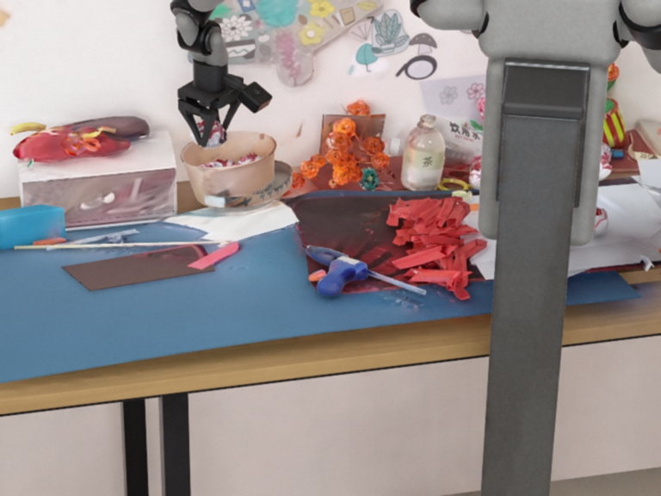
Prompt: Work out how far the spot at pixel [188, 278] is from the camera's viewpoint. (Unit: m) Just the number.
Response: 3.11

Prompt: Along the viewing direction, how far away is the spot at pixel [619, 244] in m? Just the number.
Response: 3.21

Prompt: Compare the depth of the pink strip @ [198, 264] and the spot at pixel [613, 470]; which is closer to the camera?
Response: pink strip @ [198, 264]

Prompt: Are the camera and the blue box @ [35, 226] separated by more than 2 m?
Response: Yes

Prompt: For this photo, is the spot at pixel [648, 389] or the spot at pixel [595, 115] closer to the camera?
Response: spot at pixel [595, 115]

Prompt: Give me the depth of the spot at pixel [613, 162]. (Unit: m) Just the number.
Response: 3.51

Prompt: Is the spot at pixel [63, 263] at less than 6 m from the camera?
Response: Yes

